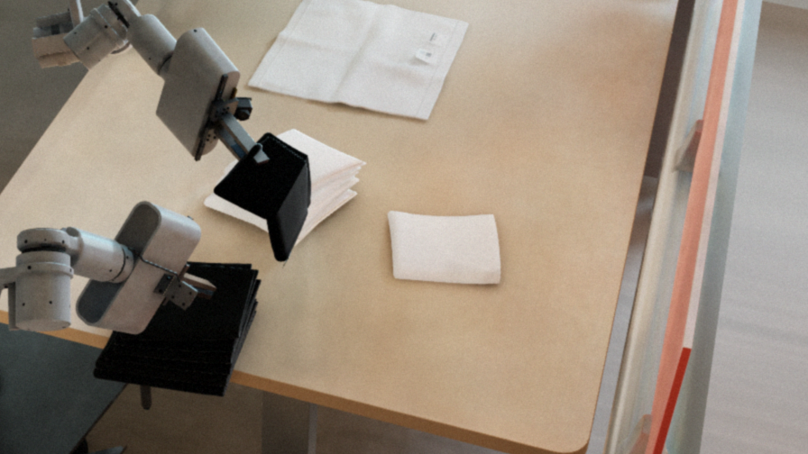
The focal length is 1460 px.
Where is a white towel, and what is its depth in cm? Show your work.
Position in the image: (362, 49)
Edges: (276, 39), (449, 69)
Apparent size = √((449 − 276)² + (69 − 39)²) = 176 px
True size ≈ 30.0 cm
Depth = focal length × true size ÷ apparent size = 1460 × 30.0 ÷ 176 = 248.9 cm
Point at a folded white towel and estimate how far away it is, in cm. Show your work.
Position in the image: (442, 243)
Edges: (391, 245), (499, 249)
Apparent size = √((499 − 391)² + (249 − 245)²) = 108 px
True size ≈ 15.4 cm
Depth = focal length × true size ÷ apparent size = 1460 × 15.4 ÷ 108 = 208.2 cm
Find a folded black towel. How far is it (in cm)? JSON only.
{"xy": [270, 187], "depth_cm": 188.8}
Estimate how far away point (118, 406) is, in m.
2.873
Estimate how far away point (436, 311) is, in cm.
202.6
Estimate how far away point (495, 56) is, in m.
2.478
